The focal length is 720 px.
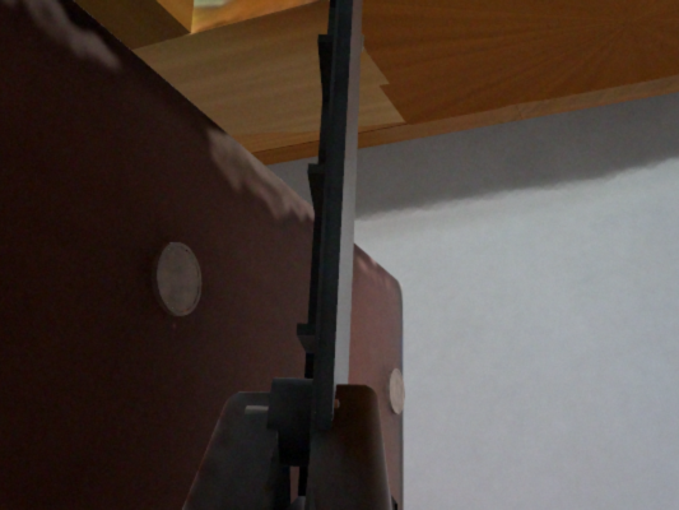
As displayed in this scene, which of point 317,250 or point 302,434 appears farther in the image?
point 317,250

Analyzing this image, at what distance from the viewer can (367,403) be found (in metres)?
0.073

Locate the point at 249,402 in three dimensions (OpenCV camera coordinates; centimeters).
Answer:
(-0.9, 1.5, 7.5)

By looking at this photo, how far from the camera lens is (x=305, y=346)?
81 mm

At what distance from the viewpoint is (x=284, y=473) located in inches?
3.00

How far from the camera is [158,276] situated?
0.190m

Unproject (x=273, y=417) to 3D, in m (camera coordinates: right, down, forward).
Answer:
(-0.006, 0.016, 0.069)

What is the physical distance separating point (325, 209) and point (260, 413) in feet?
0.071

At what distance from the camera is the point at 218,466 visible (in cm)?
6.2

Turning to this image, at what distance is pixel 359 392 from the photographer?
0.076 m

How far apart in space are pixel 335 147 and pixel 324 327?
0.020 meters

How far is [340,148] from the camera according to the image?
0.076 m

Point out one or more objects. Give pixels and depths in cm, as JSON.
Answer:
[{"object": "dark grey cover plate", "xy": [326, 339], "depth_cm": 6.9}, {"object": "coin", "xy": [178, 277], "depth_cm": 19.8}]

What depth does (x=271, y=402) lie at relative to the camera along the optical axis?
0.229ft

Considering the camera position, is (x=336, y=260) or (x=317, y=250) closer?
(x=336, y=260)

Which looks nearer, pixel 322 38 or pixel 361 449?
pixel 361 449
